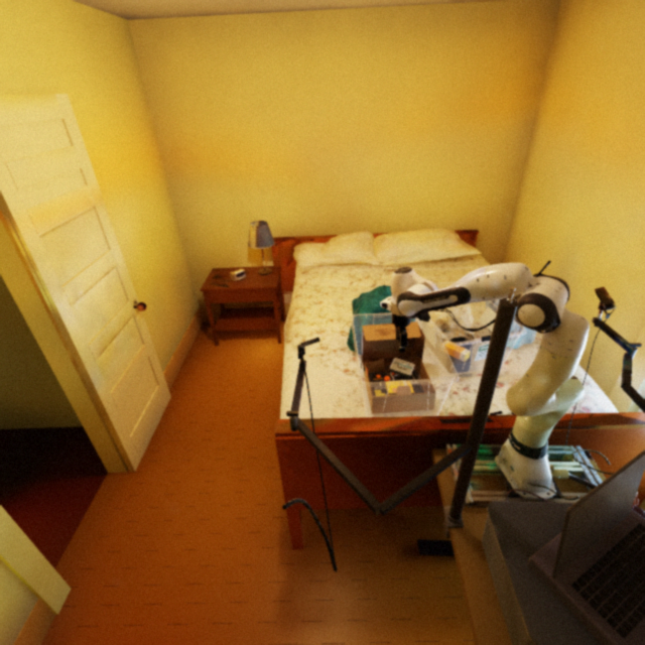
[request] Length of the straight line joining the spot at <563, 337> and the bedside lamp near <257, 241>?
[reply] 2.5 m
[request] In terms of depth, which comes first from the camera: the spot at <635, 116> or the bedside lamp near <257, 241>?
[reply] the spot at <635, 116>
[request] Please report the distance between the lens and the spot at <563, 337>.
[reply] 1.1 m
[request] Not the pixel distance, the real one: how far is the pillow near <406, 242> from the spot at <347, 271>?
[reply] 0.5 m
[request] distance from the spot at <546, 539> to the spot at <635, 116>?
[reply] 2.0 m
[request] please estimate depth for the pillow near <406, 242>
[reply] 3.0 m
